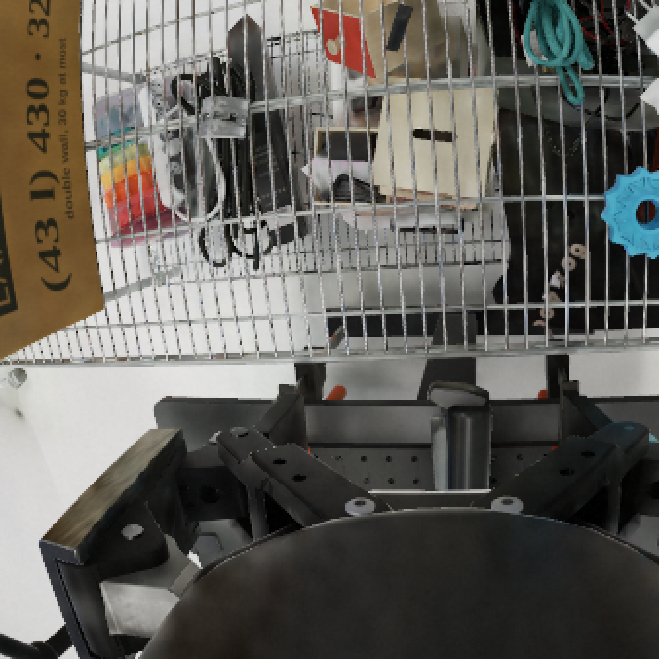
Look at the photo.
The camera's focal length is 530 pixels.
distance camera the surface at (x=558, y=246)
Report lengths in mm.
751

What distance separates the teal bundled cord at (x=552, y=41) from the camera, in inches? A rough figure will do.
15

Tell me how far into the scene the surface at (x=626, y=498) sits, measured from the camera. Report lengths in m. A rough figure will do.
0.11

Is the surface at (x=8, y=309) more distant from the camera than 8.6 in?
yes

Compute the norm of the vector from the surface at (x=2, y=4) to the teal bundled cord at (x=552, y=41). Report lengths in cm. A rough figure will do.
54

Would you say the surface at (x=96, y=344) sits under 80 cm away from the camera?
no

